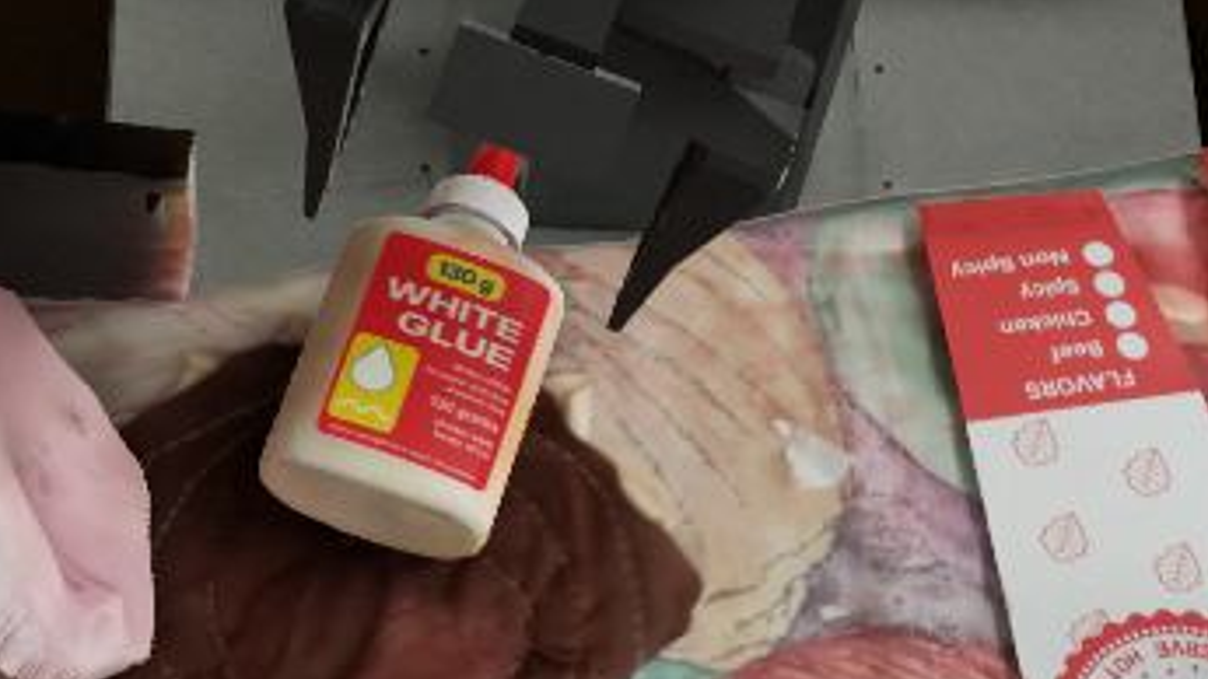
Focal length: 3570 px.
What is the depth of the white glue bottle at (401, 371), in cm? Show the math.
Physical size ≈ 6.2 cm
Opposite edges: (307, 339), (528, 415)
Size in the image = √((528 - 307)² + (415 - 339)²) = 234 px
Depth = focal length × physical size / size in the image = 3570 × 6.2 / 234 = 94.6 cm
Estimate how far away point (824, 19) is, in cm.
146.7
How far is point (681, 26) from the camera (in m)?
0.834
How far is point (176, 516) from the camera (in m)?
0.968
